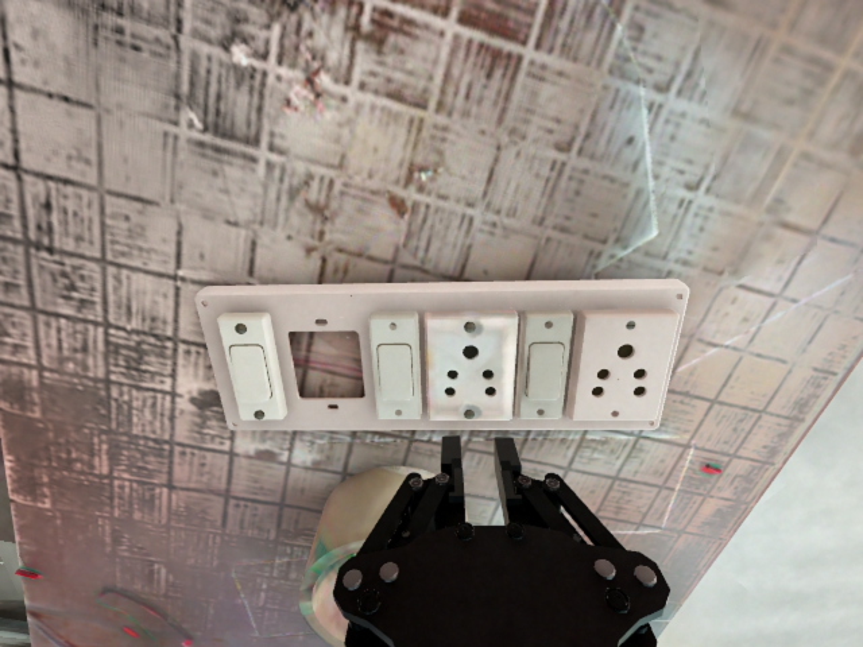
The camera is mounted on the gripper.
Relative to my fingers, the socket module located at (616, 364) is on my right.
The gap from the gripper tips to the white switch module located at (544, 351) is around 5.4 cm.
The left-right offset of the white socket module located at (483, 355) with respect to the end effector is 0.3 cm to the right.
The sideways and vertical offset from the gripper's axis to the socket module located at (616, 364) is 6.5 cm to the right and 3.2 cm up.
